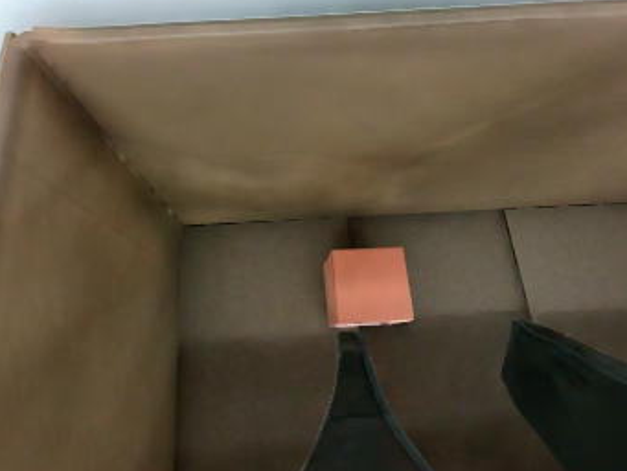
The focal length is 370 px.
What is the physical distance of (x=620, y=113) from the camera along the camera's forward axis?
0.149 m

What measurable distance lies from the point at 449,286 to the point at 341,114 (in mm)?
138

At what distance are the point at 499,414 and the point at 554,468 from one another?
0.034 metres

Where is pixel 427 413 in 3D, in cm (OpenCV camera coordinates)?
(5.8, 9.2, 20.4)

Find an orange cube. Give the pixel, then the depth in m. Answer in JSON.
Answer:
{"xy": [377, 271], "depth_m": 0.181}

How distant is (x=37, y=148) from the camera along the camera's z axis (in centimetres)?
8.6

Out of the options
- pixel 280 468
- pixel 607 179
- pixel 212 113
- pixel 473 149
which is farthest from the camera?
pixel 607 179

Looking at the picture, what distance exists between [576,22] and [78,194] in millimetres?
144

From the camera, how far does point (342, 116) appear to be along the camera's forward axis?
128 mm

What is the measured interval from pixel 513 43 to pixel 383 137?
5.1 cm

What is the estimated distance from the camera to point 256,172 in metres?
0.160

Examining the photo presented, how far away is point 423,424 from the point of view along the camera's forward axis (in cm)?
20.2

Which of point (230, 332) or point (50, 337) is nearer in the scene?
point (50, 337)

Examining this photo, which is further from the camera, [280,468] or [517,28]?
[280,468]

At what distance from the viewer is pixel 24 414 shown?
0.079 meters

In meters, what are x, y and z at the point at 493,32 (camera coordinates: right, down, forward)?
(0.047, -0.054, 0.101)

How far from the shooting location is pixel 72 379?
0.322 feet

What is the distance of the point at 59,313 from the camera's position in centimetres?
9.3
